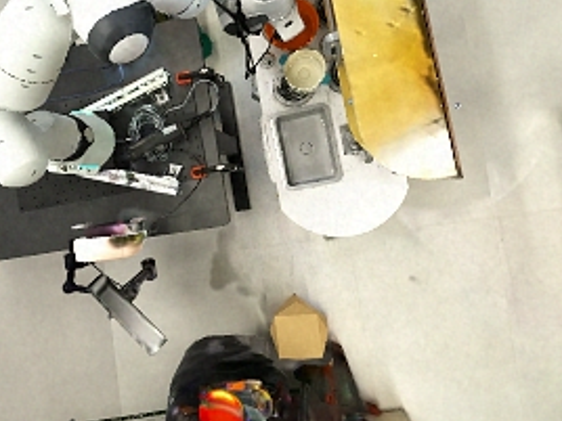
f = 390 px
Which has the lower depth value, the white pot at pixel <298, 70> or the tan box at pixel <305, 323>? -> white pot
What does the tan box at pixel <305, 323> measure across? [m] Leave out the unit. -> 0.2
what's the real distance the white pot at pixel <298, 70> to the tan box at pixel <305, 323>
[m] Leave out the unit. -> 1.0
